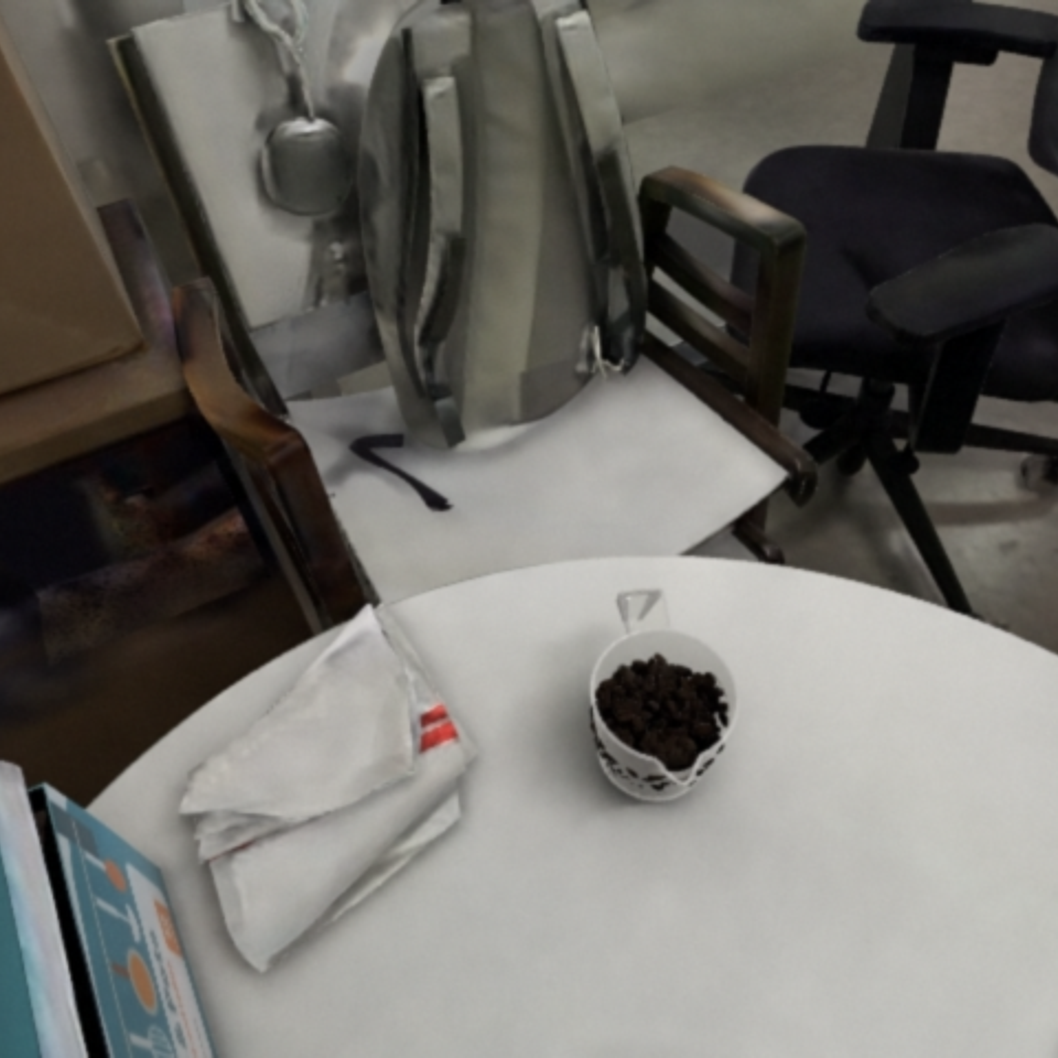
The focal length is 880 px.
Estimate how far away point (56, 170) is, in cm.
65.0
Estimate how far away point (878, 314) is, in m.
0.904
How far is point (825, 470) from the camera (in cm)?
161.5
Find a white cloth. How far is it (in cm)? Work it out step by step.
Pixel: (250, 794)
Edge pixels: (205, 861), (407, 672)
Apparent size = √((407 - 205)² + (861 - 672)²) = 277 px
Real size ≈ 15.7 cm
Distance = focal length · real size / apparent size = 880 · 15.7 / 277 = 49.9 cm
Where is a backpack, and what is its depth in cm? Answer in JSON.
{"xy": [450, 106], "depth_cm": 74.4}
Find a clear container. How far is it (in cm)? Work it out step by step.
Pixel: (649, 611)
Edge pixels: (632, 795), (685, 632)
Apparent size = √((685 - 632)² + (795 - 632)²) = 171 px
Real size ≈ 10.4 cm
Distance = focal length · real size / apparent size = 880 · 10.4 / 171 = 53.5 cm
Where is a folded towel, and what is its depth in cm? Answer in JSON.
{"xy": [263, 907], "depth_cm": 49.6}
